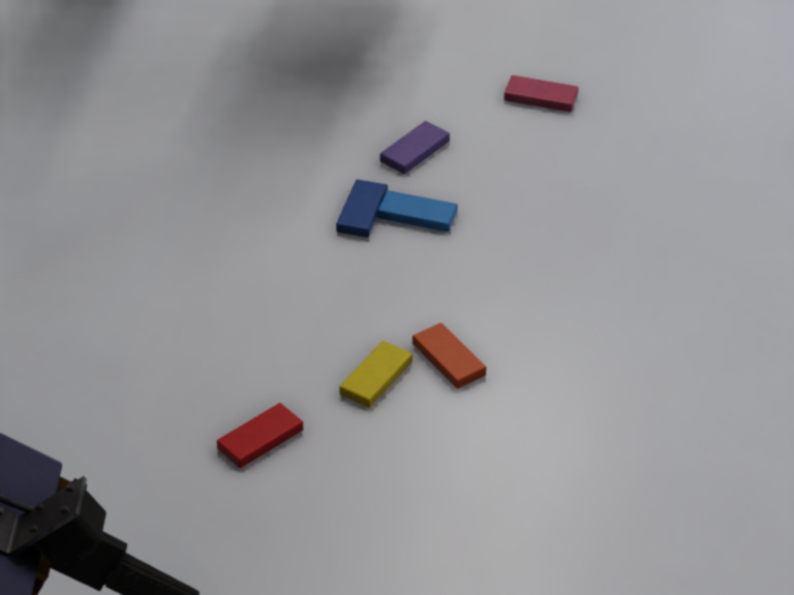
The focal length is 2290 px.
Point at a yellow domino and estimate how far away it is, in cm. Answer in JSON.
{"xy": [387, 362], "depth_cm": 122.6}
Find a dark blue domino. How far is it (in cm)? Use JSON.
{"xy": [361, 211], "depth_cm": 132.0}
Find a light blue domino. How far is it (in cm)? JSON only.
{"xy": [419, 207], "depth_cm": 132.3}
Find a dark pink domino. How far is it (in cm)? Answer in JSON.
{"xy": [566, 101], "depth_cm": 140.0}
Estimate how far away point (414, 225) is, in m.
1.322
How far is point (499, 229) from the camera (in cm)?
132.0
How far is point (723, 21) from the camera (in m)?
1.478
